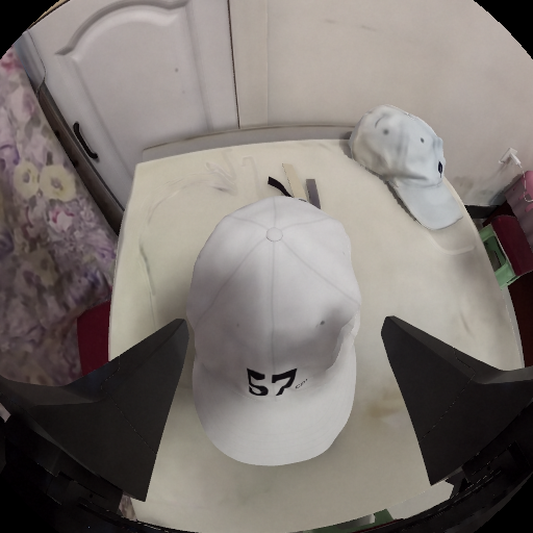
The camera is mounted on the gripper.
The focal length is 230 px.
(1) which direction should the robot hand go, and how much, to face the pale blue cap @ column 407, row 161 straight on
Solution: To line the gripper up with the pale blue cap @ column 407, row 161, it should move 226 mm to the right and 103 mm up.
(2) Need to know: does aligning with the white cap @ column 260, row 347 require a leftward move of the jaws?
Solution: Yes.
(3) In the image from the wrist camera, what shift lines the gripper up on the beige strip @ column 289, row 169?
Solution: Aiming the tool tip at the beige strip @ column 289, row 169 without moving forward requires 33 mm to the right and 73 mm up.
(4) does point column 210, row 370 fall within 300 mm of gripper tips
Solution: Yes.
(5) How much do the fingers need to go left or right to get in line with point column 182, row 220?
Solution: Taken left-right from the claw, point column 182, row 220 is located 144 mm to the left.
(6) As viewed from the wrist camera, by how much is the white cap @ column 260, row 347 above or below the gripper's line?
Solution: The end-effector-frame vertical offset from the gripper line to the white cap @ column 260, row 347 comes out to 46 mm down.
(7) How far from the tips of my gripper is point column 282, row 451?
Solution: Straight-line range from the fingertips to point column 282, row 451: 167 mm.
